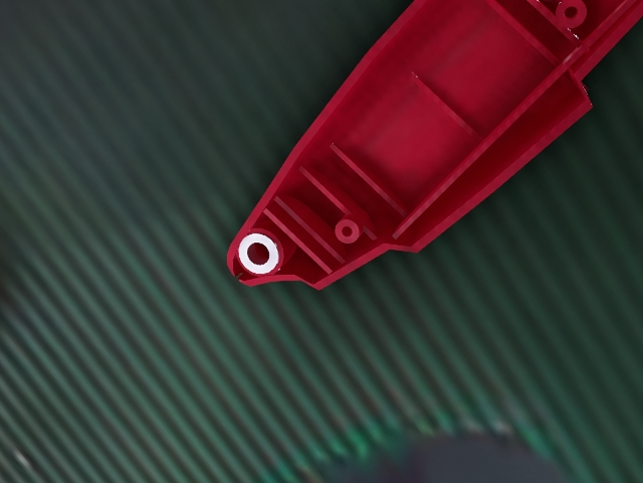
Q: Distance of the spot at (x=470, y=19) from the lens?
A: around 17.8 cm
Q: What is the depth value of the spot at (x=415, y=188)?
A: around 19.3 cm
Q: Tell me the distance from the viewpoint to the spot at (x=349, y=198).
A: around 19.6 cm
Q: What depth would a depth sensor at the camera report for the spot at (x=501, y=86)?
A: around 18.2 cm
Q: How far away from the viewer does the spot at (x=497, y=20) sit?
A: around 17.7 cm
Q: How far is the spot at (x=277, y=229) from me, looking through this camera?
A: around 19.4 cm
